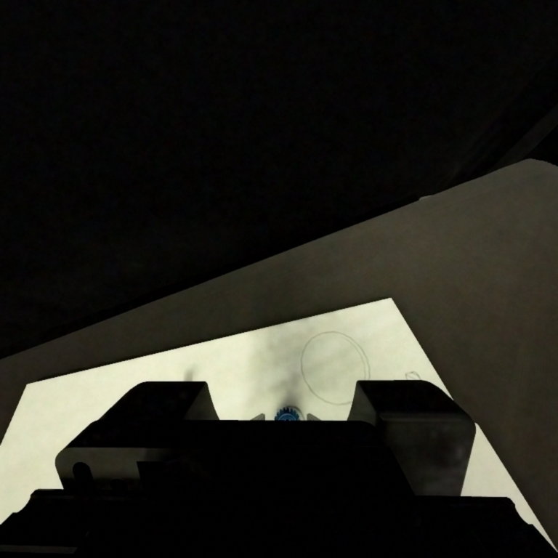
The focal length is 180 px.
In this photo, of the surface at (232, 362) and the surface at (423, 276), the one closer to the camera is the surface at (232, 362).
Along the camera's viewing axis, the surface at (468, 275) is 22 cm out.
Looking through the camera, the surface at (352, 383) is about 16 cm away.
